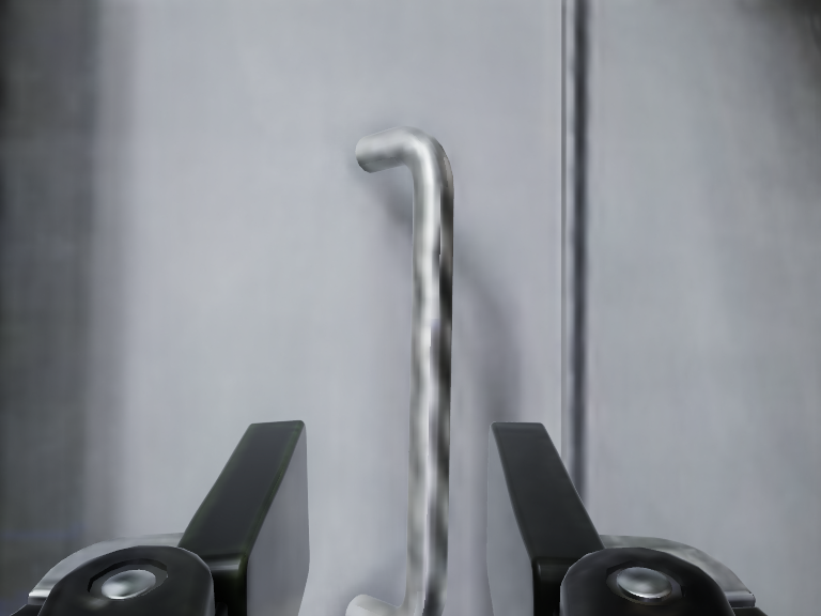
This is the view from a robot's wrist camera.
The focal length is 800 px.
In the wrist camera image, the vertical offset of the point at (x=730, y=206) from the gripper's pointing line is 2 centimetres up.
The off-center distance of the point at (x=703, y=381) from the gripper centerline is 11 centimetres to the right.
The move that takes the tool tip to the point at (x=3, y=319), in its own frame, is 7 centimetres to the left, 2 centimetres up and 3 centimetres forward.
Projected onto the approach axis, the distance from the fingertips to the point at (x=730, y=206) comes to 22 centimetres.
In the left-right direction, the point at (x=730, y=206) is displaced from the claw by 13 centimetres to the right.
From where the picture was taken, the point at (x=703, y=381) is about 30 centimetres away.
